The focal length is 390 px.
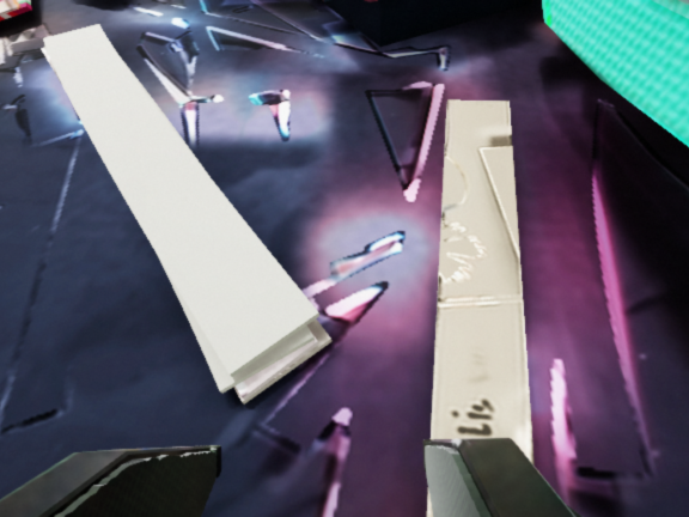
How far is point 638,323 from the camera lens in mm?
127

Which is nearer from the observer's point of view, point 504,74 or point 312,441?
point 312,441

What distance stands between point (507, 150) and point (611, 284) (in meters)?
0.074

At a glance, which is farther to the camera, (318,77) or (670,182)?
(318,77)

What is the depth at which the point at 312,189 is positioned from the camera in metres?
0.173

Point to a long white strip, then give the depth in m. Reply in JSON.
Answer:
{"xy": [267, 375], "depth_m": 0.122}

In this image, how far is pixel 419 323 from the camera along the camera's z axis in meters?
0.134

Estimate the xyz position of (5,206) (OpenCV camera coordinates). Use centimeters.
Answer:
(-14.5, -2.2, 18.0)

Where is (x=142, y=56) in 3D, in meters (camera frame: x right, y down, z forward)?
(-0.120, -0.121, 0.246)

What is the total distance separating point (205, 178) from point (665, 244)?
0.603 feet

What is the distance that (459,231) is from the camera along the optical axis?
15.1 centimetres

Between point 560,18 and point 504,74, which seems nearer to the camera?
point 560,18

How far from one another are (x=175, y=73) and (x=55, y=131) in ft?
0.224

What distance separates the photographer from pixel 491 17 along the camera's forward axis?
252 mm

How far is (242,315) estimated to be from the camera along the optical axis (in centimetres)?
12.6

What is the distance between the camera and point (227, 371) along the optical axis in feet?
0.379

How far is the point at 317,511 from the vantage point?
10.6cm

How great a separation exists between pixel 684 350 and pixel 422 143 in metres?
0.131
